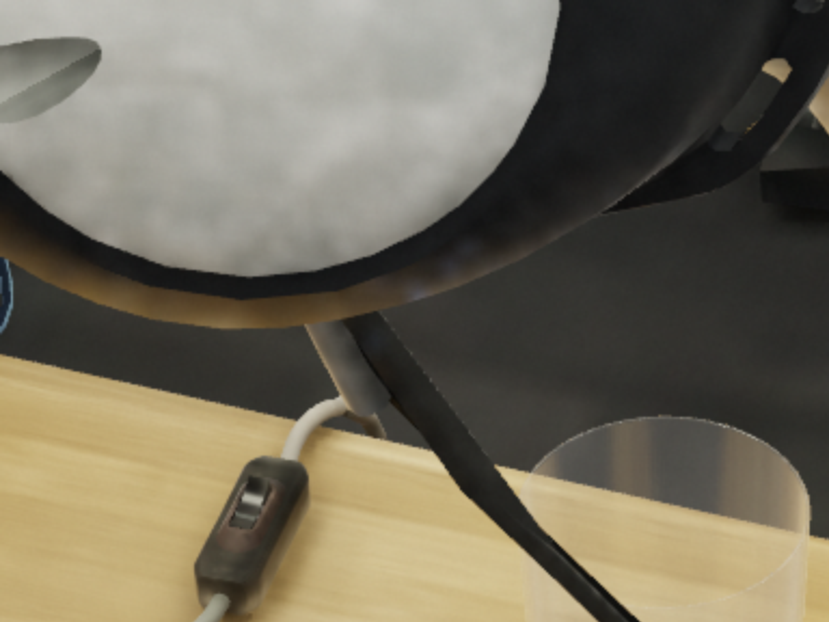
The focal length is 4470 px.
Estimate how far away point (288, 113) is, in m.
0.47
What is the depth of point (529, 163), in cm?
48.9
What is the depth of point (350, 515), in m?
1.48
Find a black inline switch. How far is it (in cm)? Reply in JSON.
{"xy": [277, 508], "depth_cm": 145.3}
